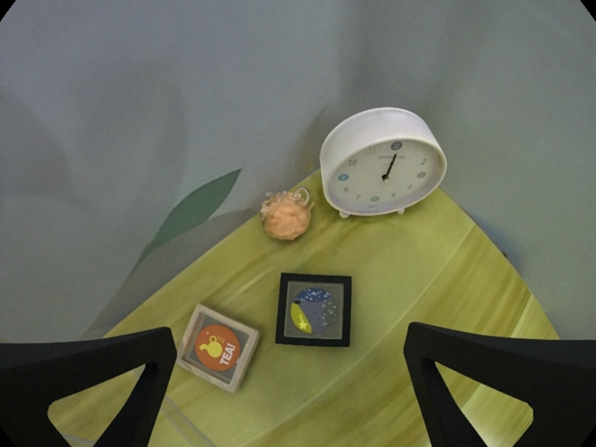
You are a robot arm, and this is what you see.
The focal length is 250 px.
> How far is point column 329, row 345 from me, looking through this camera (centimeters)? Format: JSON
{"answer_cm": 20.2}
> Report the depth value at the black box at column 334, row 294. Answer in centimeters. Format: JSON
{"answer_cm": 22.8}
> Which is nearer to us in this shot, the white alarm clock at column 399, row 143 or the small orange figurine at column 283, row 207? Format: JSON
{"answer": "white alarm clock"}
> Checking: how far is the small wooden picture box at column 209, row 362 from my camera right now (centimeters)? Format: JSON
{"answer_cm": 20.1}
